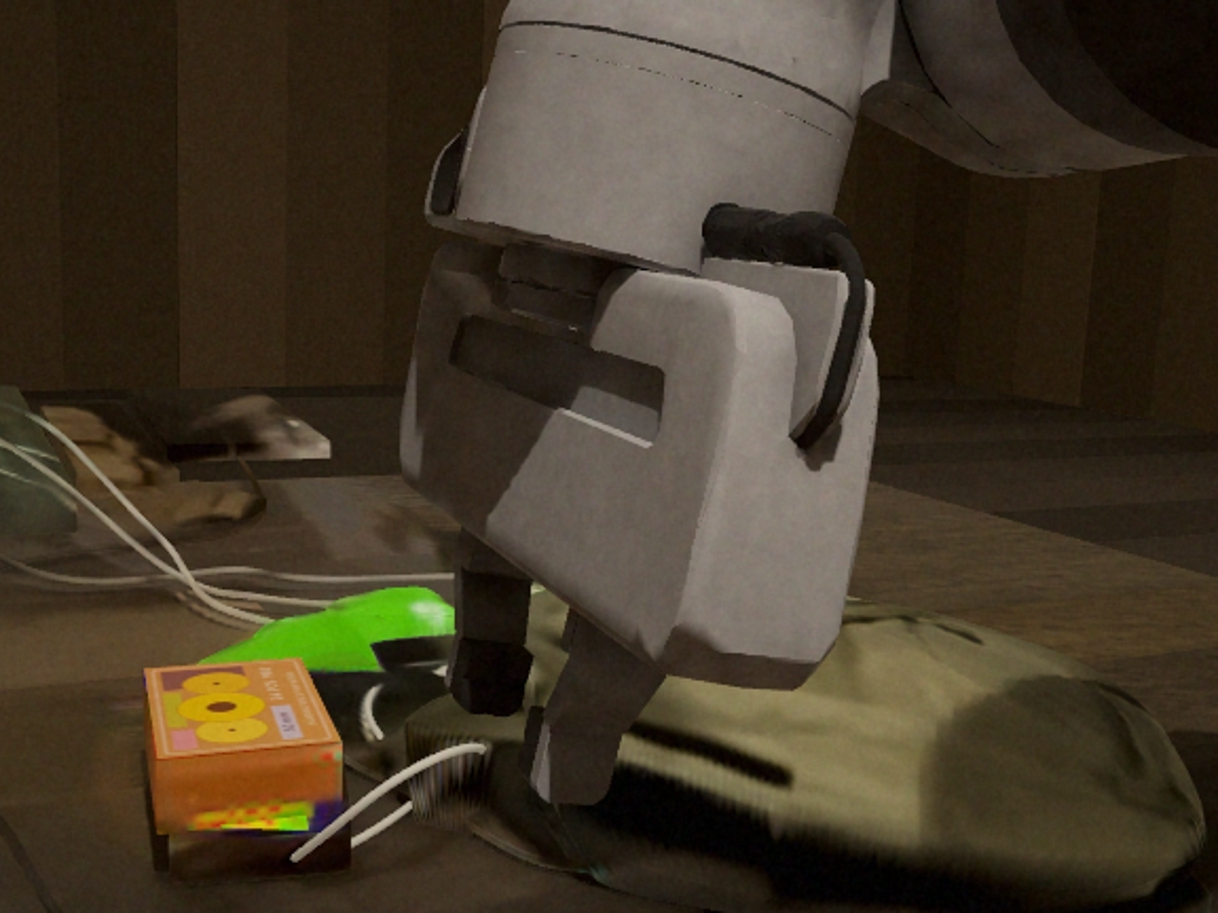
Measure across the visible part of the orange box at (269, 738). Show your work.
Physical size ≈ 10.8 cm
Endpoints: (146, 752), (336, 731)
Size in pixels = √((336 - 146)² + (752 - 731)²) = 191 px
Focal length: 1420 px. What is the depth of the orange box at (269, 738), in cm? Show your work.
Depth = focal length · physical size / size in pixels = 1420 · 10.8 / 191 = 80.3 cm
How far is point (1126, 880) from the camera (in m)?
0.748
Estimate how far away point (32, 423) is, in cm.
190.1
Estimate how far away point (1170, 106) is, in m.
0.262
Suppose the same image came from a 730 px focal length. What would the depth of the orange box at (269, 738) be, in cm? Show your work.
Depth = focal length · physical size / size in pixels = 730 · 10.8 / 191 = 41.3 cm
